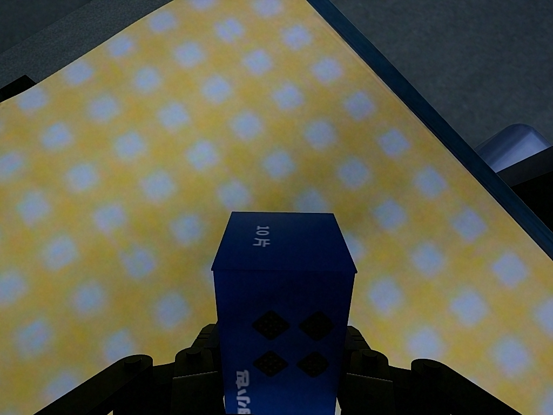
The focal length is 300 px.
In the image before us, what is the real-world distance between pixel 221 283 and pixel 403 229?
25.4 cm

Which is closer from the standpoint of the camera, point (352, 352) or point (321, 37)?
point (352, 352)

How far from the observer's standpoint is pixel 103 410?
3.15 inches

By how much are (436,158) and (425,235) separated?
0.279 feet

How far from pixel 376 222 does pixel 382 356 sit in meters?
0.216

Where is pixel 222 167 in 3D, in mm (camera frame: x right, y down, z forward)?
(-57, -42, 320)

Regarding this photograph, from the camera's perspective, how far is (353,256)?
11.81 inches

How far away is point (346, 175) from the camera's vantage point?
0.319m

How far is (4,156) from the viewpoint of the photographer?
0.322 metres

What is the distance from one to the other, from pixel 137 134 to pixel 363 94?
252 millimetres

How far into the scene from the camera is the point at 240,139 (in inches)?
12.89

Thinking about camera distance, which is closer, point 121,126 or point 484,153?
point 121,126

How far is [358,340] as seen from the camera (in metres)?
0.128

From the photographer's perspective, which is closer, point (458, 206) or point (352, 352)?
point (352, 352)

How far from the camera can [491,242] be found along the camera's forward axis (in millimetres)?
303

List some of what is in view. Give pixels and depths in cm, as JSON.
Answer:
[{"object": "blue cookie box", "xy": [276, 296], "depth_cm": 9.9}]

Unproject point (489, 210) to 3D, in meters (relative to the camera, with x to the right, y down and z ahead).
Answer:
(0.217, 0.003, 0.311)

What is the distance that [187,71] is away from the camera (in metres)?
0.346
